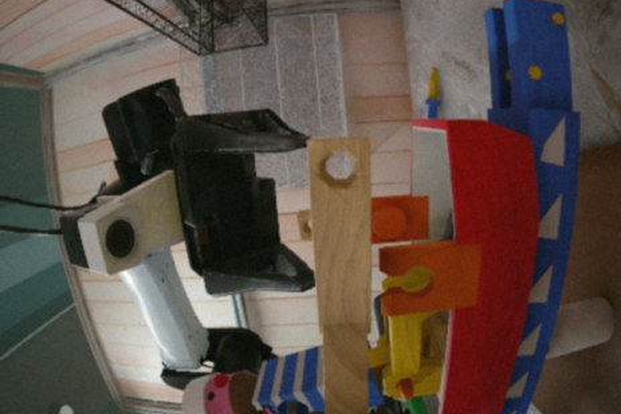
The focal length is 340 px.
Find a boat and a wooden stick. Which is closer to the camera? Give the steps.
Boat: pixel (475, 319), depth ≈ 10.3 cm
Wooden stick: pixel (344, 247), depth ≈ 8.1 cm
Comparison: 8.1 < 10.3
Closer to the camera: wooden stick
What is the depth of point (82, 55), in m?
0.608
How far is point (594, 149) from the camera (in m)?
0.143
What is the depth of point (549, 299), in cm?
12.0
